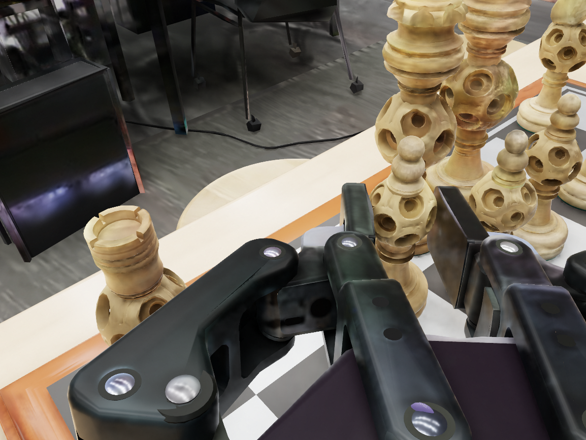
Prompt: i need the depth for the pale pawn seen at <514, 204>
Tell me briefly.
Response: About 0.168 m from the camera.

Prompt: i need the depth for point <7, 277>
Tell me briefly.
Response: About 1.704 m from the camera.

Prompt: i need the depth for point <498, 288>
Tell me briefly.
Response: About 0.111 m from the camera.

